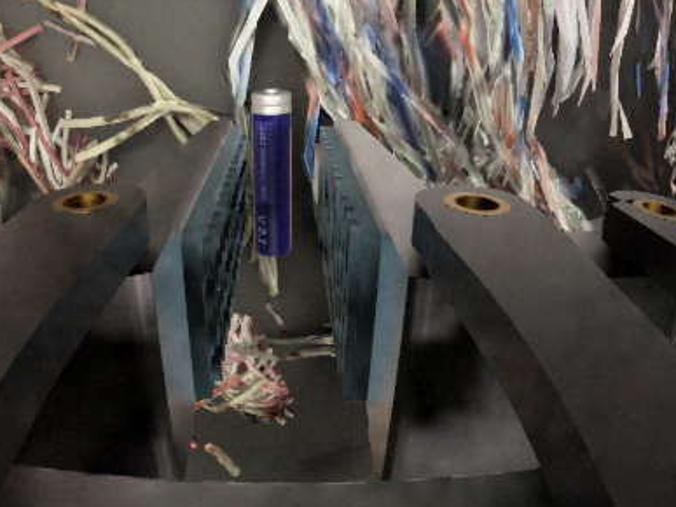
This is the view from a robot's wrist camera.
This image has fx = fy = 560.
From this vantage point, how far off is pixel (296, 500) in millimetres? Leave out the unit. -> 24
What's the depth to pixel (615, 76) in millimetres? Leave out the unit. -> 132
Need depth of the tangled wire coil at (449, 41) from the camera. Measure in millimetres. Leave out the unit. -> 105
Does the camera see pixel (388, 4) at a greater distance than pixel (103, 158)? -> No
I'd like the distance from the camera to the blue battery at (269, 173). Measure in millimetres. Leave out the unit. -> 140
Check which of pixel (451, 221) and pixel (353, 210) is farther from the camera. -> pixel (353, 210)
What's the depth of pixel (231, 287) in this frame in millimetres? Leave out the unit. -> 83
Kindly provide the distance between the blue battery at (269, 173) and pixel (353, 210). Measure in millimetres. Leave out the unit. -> 79
